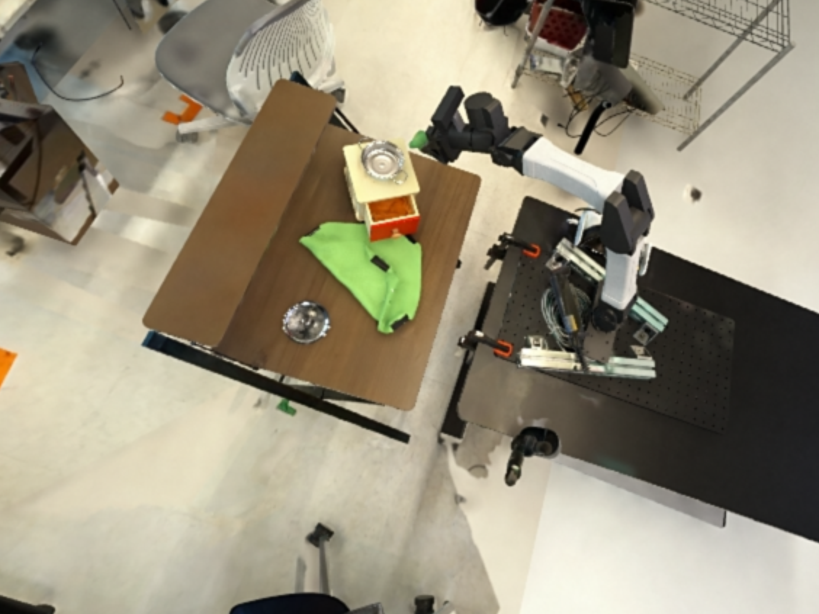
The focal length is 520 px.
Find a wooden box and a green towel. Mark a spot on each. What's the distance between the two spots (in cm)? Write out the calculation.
Wooden box: at (368, 185), depth ≈ 119.0 cm
Green towel: at (346, 253), depth ≈ 122.7 cm
Difference in the image plane ≈ 17.0 cm
Depth difference = 122.7 - 119.0 = 3.7 cm
Distance = sqrt(difference in the image plane^2 + depth difference^2) = sqrt(17.0^2 + 3.7^2) = 17.4 cm
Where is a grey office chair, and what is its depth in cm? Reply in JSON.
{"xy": [238, 74], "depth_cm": 142.4}
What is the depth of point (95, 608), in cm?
141.5
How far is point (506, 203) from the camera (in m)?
2.209
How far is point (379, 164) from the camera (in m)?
1.216
